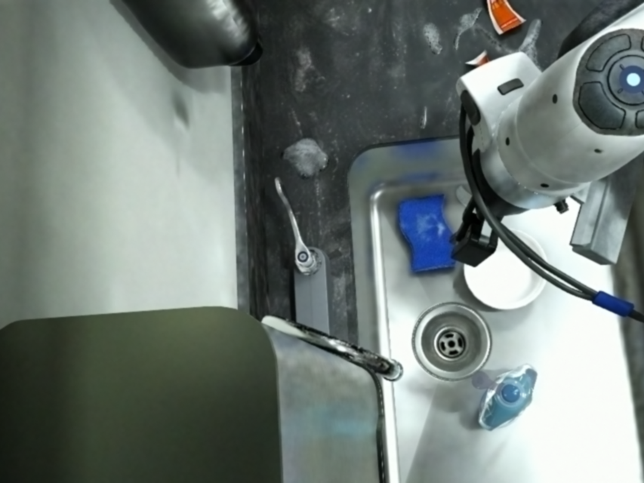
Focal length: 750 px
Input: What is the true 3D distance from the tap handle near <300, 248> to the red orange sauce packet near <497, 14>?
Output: 43.5 cm
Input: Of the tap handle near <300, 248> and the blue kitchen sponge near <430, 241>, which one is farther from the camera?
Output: the blue kitchen sponge
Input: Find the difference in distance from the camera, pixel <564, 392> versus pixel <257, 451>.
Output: 77.3 cm
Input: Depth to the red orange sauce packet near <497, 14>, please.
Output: 105.4 cm
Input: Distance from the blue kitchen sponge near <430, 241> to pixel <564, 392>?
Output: 29.0 cm
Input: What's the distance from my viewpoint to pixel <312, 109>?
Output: 108.0 cm
